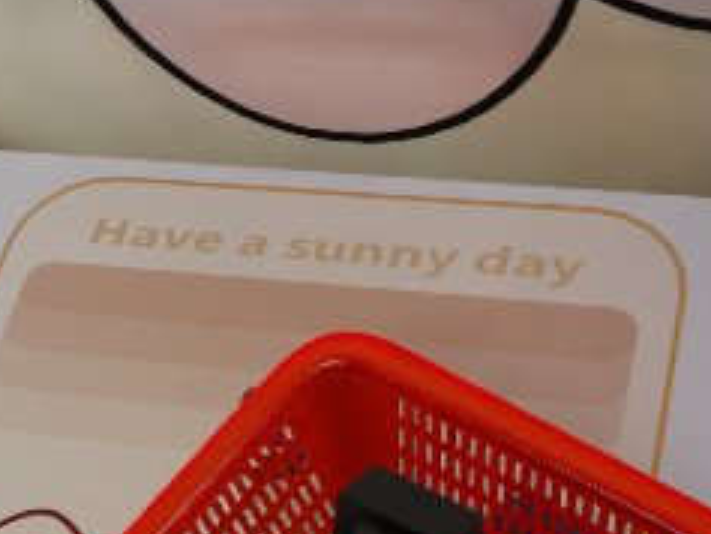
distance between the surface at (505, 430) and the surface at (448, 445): 0.031 meters.
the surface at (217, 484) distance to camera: 0.749 meters.
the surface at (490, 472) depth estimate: 0.755 meters.
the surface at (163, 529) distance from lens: 0.737 meters.
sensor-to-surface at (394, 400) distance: 0.771 meters.
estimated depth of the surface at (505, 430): 0.742 meters.
